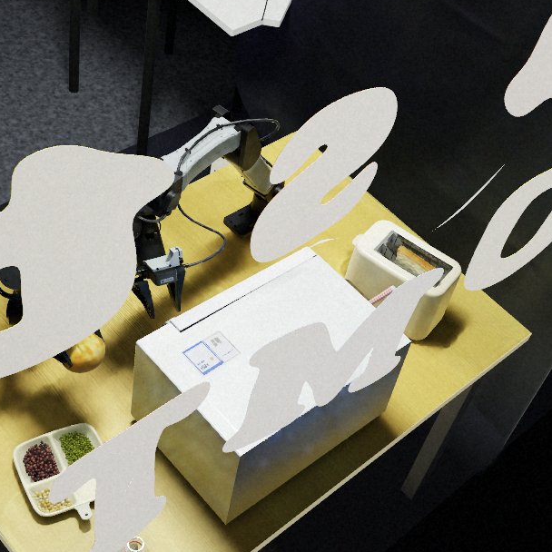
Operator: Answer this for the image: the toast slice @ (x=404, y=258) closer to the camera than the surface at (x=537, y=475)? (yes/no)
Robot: yes
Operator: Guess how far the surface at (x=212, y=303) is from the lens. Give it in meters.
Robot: Depth: 1.92 m.
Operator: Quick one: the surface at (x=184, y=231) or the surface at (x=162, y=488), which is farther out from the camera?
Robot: That's the surface at (x=184, y=231).
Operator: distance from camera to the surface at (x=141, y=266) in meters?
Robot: About 1.93 m from the camera.
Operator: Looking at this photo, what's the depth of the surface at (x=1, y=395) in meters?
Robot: Depth: 2.01 m.
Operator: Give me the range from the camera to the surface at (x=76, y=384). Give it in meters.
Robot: About 2.06 m from the camera.
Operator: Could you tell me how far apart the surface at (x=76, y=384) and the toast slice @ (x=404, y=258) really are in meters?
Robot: Close to 0.72 m.
